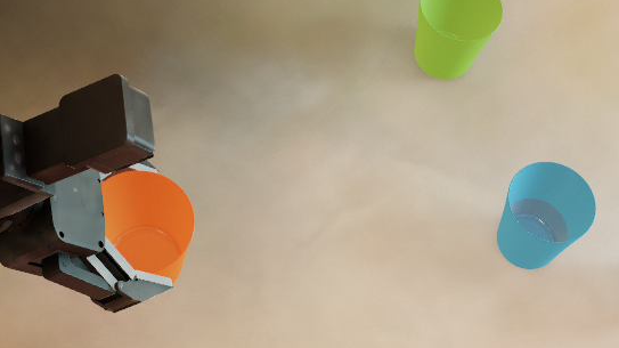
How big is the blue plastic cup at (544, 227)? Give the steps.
Real size ≈ 9.9 cm
Opposite edges: (534, 269), (561, 164)
Size in pixels = √((561 − 534)² + (269 − 164)²) = 108 px
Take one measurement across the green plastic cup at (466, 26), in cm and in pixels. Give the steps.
Real size ≈ 7.6 cm
Opposite edges: (417, 21), (495, 29)
Size in pixels = √((495 − 417)² + (29 − 21)²) = 78 px
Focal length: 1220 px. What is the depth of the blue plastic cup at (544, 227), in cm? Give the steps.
Depth = focal length × real size ÷ size in pixels = 1220 × 9.9 ÷ 108 = 111.8 cm
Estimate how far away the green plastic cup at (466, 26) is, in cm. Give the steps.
Depth = focal length × real size ÷ size in pixels = 1220 × 7.6 ÷ 78 = 118.9 cm
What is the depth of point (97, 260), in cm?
81.2
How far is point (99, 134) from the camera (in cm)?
69.9
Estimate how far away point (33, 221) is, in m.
0.771
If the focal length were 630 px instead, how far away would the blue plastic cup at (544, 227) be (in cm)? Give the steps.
Depth = focal length × real size ÷ size in pixels = 630 × 9.9 ÷ 108 = 57.8 cm
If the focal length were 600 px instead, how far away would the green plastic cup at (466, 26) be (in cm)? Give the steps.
Depth = focal length × real size ÷ size in pixels = 600 × 7.6 ÷ 78 = 58.5 cm
